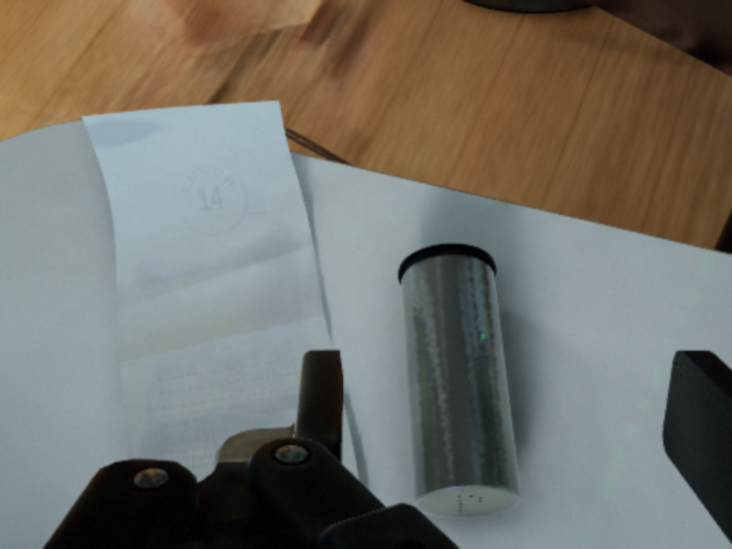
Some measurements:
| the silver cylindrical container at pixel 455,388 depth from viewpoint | 0.258 m |
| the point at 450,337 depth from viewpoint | 0.267 m |
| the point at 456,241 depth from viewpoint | 0.325 m |
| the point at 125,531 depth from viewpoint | 0.100 m |
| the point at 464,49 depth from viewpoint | 1.347 m |
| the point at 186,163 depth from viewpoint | 0.344 m |
